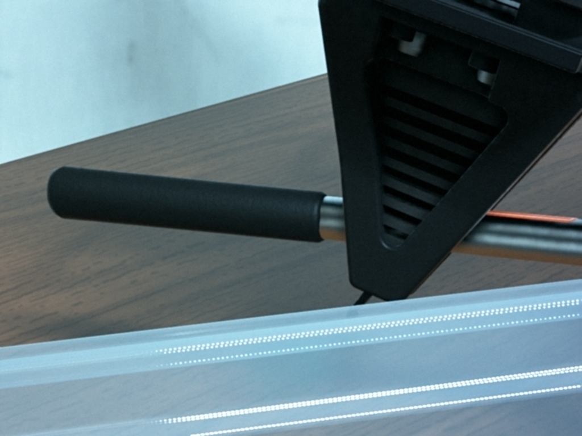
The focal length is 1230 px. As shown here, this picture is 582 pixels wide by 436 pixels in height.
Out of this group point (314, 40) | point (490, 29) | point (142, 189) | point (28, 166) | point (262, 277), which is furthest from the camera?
point (314, 40)

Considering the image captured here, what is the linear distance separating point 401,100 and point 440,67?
0.018 m

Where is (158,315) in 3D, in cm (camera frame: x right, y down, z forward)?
(-4.7, 3.5, 44.0)

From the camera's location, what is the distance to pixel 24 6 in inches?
21.28

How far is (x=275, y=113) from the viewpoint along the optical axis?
0.603 meters

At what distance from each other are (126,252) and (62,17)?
5.16 inches

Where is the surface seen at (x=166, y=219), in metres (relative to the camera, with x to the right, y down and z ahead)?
(-0.033, 0.001, 0.331)

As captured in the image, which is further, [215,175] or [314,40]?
[314,40]

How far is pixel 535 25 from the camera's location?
0.253 m

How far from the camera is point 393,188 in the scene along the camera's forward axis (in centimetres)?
30.6

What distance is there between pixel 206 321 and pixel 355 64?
169 mm

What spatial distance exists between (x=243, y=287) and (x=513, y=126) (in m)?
0.194

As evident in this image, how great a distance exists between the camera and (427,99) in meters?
0.299

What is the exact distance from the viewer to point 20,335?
431 millimetres

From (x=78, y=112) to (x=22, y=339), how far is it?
0.172 metres

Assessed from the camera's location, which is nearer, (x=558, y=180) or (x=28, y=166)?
(x=558, y=180)

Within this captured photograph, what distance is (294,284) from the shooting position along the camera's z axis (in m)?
0.455

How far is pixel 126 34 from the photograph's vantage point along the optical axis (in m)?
0.574

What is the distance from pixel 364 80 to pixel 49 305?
0.660ft

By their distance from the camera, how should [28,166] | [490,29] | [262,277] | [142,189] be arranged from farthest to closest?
[28,166] > [262,277] > [142,189] > [490,29]

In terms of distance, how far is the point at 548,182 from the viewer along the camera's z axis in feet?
1.715

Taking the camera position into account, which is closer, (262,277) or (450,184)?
(450,184)

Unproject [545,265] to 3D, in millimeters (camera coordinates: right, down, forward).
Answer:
(95, 18, 460)
